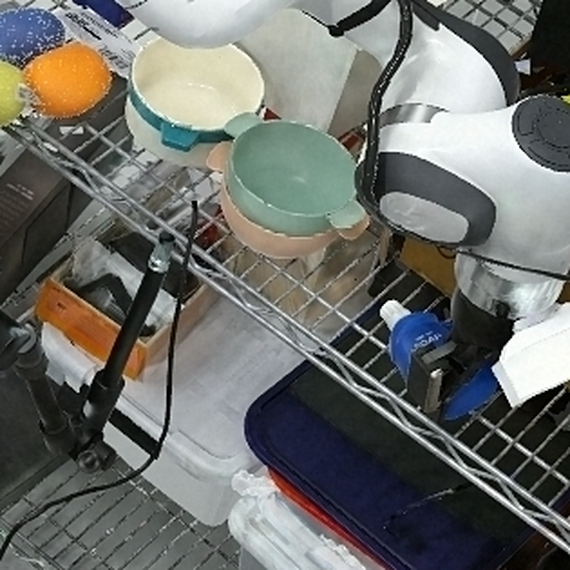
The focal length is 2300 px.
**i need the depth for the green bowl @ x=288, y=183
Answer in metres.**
about 2.10 metres

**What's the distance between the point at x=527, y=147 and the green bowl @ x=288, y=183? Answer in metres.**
about 0.45 metres

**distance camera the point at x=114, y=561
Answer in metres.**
about 2.70 metres

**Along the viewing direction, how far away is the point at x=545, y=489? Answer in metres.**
about 2.44 metres

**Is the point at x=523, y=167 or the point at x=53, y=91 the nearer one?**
the point at x=523, y=167

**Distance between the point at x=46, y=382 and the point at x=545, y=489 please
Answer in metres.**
about 0.90 metres

